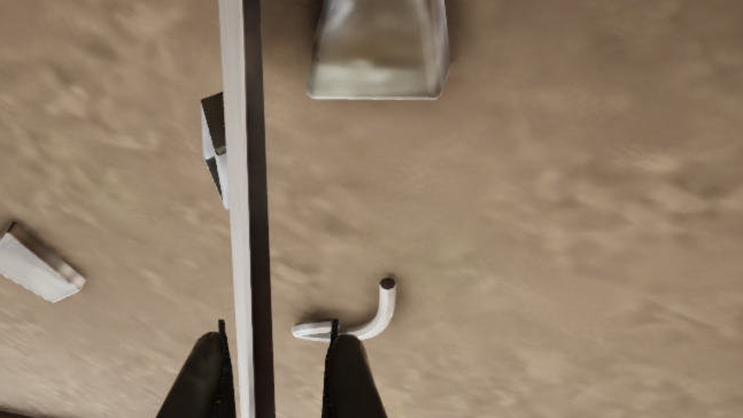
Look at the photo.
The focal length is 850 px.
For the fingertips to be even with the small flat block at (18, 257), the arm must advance 0.22 metres.
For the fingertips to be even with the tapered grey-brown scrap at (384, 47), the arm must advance 0.12 metres.
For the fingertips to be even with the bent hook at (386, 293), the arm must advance 0.15 metres.
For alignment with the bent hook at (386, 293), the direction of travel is right.
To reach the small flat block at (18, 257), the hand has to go left.
